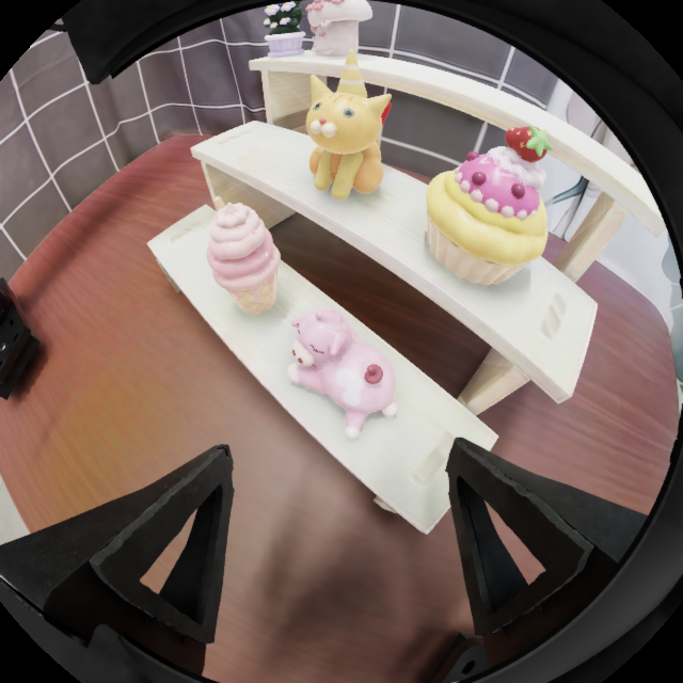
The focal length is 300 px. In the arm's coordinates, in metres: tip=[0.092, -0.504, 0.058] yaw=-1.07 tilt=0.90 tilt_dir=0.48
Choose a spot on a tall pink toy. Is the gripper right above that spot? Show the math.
Tall pink toy: pixel (254, 270)
Where the gripper would land: (337, 474)
Gap right in the image ~ -0.039 m
Gap up in the image ~ 0.087 m
Image right, in the arm's axes = (cos(yaw), sin(yaw)) = (cos(-1.07), sin(-1.07)) = (0.480, -0.877)
Image up, in the arm's axes = (-sin(yaw), cos(yaw)) = (0.877, 0.480)
Move = gap right * image right + gap up * image up = -0.039 * (0.480, -0.877) + 0.087 * (0.877, 0.480) = (0.058, 0.076) m
Target = tip + move = (0.092, -0.504) + (0.058, 0.076) = (0.150, -0.428) m
Length of the move = sqrt(0.058**2 + 0.076**2) = 0.096 m
Lined up (within 0.02 m)? 0.096 >= 0.02, so no
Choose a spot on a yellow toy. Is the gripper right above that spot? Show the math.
Yellow toy: pixel (491, 192)
Where the gripper would land: (337, 474)
Gap right in the image ~ 0.051 m
Gap up in the image ~ 0.071 m
Image right, in the arm's axes = (cos(yaw), sin(yaw)) = (cos(-1.07), sin(-1.07)) = (0.480, -0.877)
Image up, in the arm's axes = (-sin(yaw), cos(yaw)) = (0.877, 0.480)
Move = gap right * image right + gap up * image up = 0.051 * (0.480, -0.877) + 0.071 * (0.877, 0.480) = (0.087, -0.011) m
Target = tip + move = (0.092, -0.504) + (0.087, -0.011) = (0.179, -0.515) m
Length of the move = sqrt(0.087**2 + (-0.011)**2) = 0.088 m
Lined up (within 0.02 m)? 0.088 >= 0.02, so no
